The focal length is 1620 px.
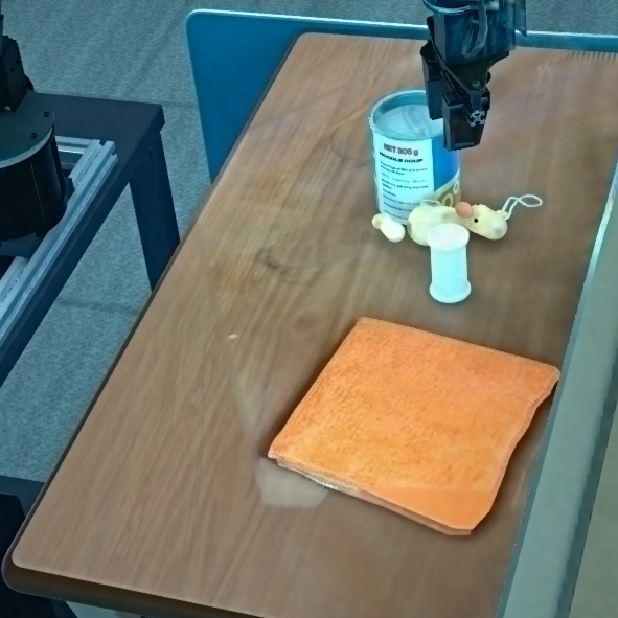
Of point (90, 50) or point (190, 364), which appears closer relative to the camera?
point (190, 364)

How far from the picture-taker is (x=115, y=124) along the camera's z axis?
1403 millimetres

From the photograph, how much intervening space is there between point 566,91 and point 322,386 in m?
0.398

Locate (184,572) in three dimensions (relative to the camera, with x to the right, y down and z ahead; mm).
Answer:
(-75, 160, 978)

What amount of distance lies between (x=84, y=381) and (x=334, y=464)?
1179 mm

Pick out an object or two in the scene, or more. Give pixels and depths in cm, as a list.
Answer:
- small cream toy [424, 221]: 117.6 cm
- orange towel [415, 440]: 103.3 cm
- white cylinder [447, 280]: 113.1 cm

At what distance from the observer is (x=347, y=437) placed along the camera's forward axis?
3.415ft

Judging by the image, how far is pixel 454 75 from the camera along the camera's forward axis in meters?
1.061

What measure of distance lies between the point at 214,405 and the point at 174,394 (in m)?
0.031

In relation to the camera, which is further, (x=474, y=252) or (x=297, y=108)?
(x=297, y=108)

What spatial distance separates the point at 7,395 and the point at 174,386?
1.094m

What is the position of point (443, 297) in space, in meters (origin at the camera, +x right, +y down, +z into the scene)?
(0.095, -0.008, 1.141)

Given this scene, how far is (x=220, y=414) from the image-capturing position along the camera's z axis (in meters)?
1.079

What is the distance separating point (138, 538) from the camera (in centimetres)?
100.3

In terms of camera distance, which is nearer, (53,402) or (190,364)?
(190,364)

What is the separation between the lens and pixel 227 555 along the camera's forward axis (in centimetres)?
98.5

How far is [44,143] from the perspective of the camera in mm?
1208

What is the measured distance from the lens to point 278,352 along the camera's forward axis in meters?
1.120
